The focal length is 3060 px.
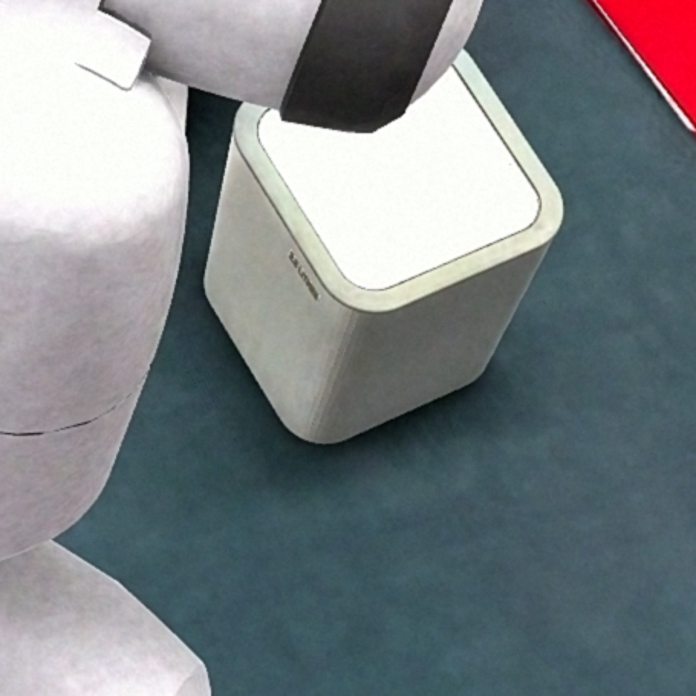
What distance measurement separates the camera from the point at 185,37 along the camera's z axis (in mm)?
957

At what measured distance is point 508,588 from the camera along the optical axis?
1613mm

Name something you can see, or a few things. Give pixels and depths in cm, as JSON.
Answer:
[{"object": "white bin", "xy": [448, 231], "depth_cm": 152.0}]

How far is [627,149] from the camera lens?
1.759 metres

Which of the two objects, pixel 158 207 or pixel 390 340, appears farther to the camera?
pixel 390 340

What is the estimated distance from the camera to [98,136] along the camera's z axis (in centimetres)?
93.9

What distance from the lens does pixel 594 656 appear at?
1603 millimetres

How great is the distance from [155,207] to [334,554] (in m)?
0.673

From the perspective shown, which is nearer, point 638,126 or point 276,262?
point 276,262

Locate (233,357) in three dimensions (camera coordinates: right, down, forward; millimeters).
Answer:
(-62, 5, 1649)

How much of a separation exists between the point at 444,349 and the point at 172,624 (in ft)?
0.654

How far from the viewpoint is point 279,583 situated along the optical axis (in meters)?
1.590

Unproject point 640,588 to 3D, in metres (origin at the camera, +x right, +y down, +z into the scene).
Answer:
(0.155, 0.128, 1.626)

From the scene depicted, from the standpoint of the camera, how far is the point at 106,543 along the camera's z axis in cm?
158.4

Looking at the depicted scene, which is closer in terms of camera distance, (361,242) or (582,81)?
(361,242)

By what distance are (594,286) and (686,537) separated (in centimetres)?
15.7

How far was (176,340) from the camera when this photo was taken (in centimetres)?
164.8

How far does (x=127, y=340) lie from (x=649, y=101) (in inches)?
33.27
